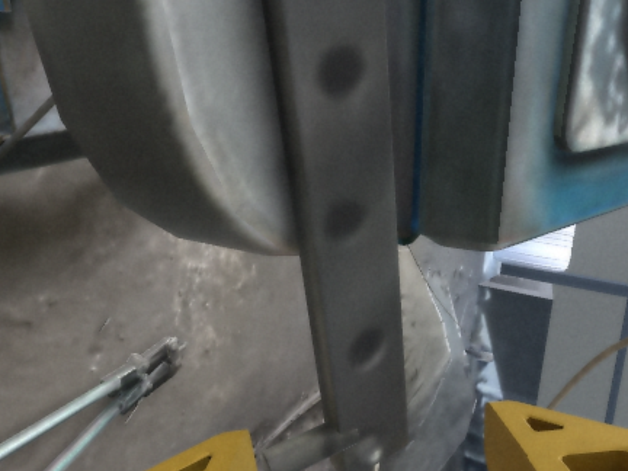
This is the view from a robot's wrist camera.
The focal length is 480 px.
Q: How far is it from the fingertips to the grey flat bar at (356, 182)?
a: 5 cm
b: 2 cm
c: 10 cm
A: a
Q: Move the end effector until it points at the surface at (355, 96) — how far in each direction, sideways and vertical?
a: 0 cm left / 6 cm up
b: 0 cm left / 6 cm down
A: a
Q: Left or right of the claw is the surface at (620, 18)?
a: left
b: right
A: b
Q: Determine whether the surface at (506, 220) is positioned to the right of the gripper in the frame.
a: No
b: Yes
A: b
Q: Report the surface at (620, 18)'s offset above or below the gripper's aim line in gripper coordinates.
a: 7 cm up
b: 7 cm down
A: a
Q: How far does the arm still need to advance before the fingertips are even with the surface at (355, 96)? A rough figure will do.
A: 3 cm
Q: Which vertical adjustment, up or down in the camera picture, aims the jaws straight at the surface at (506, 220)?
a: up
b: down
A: a
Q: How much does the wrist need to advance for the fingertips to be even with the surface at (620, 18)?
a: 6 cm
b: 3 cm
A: a
